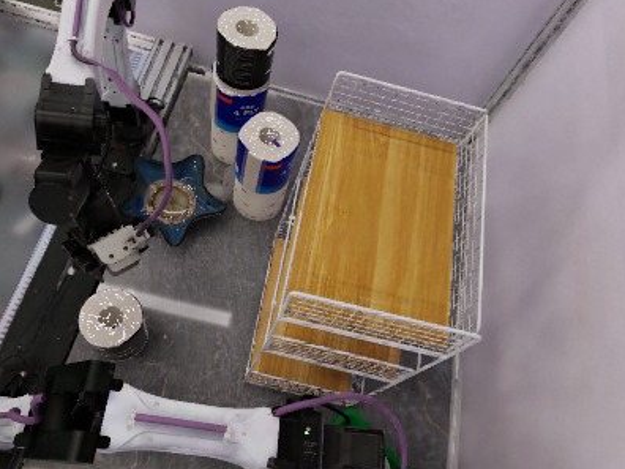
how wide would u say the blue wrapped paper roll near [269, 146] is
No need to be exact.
0.10 m

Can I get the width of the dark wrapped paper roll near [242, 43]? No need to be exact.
0.10 m

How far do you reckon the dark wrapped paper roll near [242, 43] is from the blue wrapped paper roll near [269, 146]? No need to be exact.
0.17 m

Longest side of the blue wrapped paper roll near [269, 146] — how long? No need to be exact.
0.15 m

